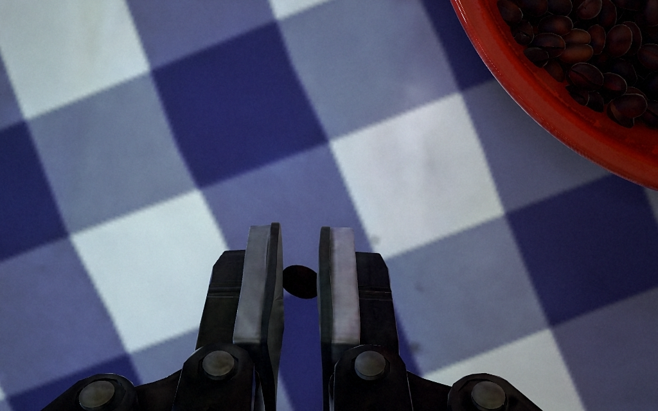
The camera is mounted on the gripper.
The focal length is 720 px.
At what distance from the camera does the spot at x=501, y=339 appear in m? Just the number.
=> 0.232
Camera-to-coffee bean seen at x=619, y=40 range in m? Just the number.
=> 0.199
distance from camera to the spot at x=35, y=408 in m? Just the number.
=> 0.237
